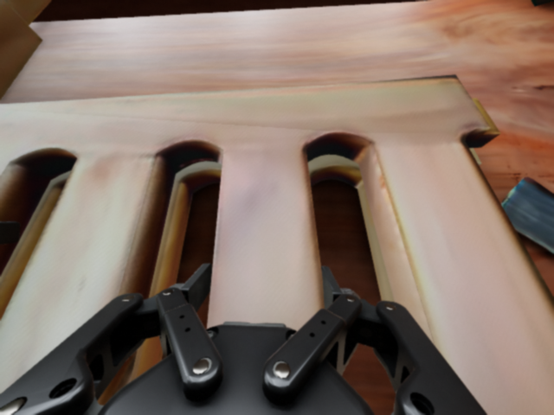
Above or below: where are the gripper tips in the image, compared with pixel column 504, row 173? below
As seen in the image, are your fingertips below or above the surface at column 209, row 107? below
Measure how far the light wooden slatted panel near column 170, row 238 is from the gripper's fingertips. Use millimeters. approx. 111 millimeters
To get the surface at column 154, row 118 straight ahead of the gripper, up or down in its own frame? up
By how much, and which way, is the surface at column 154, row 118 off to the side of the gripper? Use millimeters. left: 131 millimeters
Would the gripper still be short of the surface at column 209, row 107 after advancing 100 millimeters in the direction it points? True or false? false
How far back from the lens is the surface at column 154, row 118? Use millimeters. approx. 206 millimeters
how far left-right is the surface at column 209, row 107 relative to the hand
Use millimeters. left: 70 millimeters
